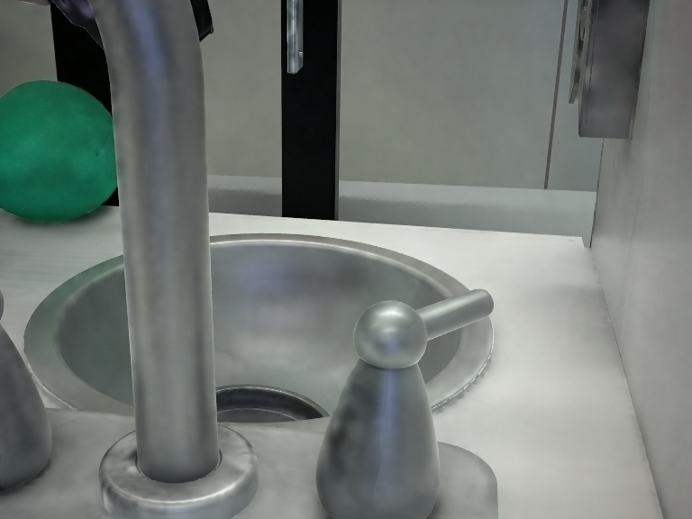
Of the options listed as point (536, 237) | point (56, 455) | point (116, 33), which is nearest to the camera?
point (116, 33)

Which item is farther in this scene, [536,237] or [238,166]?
[238,166]

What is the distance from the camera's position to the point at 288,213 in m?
1.557

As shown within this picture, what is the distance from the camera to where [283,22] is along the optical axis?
1450 mm

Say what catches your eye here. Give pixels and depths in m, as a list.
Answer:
- faucet handle (376, 467): 0.231 m
- grey faucet (168, 259): 0.221 m

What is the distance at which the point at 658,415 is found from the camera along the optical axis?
0.288 meters

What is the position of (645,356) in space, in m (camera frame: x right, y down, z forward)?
(0.091, 0.029, 0.311)

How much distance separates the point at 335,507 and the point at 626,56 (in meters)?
0.193

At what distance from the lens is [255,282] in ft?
1.443

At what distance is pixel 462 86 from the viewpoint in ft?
6.118

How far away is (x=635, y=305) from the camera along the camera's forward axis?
0.333 meters

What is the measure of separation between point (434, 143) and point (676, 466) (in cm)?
167.0

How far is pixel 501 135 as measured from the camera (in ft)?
6.222

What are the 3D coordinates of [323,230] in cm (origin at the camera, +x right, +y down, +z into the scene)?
(-1.0, -1.3, 46.0)

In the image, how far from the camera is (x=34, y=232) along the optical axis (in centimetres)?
44.8

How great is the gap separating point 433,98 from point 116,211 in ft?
4.763

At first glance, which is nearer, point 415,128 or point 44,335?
point 44,335

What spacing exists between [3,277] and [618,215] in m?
0.238
